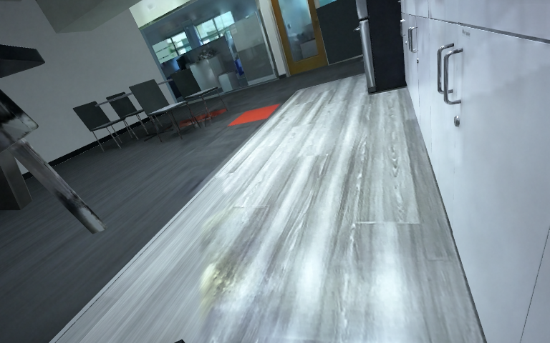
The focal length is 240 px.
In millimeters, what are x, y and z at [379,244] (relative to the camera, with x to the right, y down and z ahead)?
(360, 254, 843)

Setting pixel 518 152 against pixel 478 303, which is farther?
pixel 478 303

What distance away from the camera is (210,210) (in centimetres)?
139.7

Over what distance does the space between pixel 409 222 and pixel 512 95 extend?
688mm

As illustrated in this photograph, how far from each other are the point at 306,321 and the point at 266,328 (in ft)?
0.39

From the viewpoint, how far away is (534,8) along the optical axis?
0.765 feet

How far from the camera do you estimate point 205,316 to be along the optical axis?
0.80 meters

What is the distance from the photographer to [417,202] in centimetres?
96.2

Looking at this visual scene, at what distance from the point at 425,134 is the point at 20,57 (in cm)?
134.5

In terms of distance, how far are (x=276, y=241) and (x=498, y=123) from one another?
817 mm

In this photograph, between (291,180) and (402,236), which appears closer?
(402,236)

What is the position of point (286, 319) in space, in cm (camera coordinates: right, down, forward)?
(3.4, 43.3, 71.2)

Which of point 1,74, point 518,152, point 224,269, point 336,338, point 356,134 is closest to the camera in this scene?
point 518,152

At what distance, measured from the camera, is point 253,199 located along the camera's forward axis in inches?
53.68

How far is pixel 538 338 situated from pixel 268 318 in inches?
24.01

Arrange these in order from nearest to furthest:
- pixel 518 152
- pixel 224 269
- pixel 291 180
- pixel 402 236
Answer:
pixel 518 152
pixel 402 236
pixel 224 269
pixel 291 180

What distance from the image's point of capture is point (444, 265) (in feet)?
2.33

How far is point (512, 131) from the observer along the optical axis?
0.30 meters

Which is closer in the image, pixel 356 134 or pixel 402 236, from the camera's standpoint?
pixel 402 236

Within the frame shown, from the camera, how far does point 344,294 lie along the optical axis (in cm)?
72.7

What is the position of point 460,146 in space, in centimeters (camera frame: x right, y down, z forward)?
(41.2, -5.5, 54.1)

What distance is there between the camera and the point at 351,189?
1163 mm

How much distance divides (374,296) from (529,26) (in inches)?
26.57
